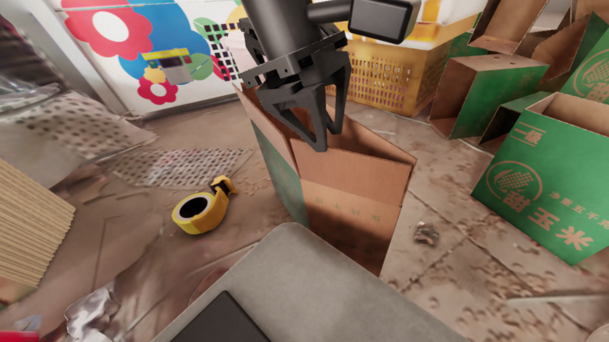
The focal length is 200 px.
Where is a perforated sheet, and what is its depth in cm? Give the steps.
Location: (130, 165)
Edges: (95, 164), (236, 170)
Size in pixels = √((236 − 95)² + (170 − 164)²) = 141 px
Real size ≈ 50.0 cm
Depth = focal length × real size ÷ size in pixels = 200 × 50.0 ÷ 141 = 70.9 cm
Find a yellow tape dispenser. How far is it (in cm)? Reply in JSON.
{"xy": [200, 200], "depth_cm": 58.0}
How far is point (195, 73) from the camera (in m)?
0.97
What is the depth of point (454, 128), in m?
0.80
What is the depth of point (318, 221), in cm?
39.0
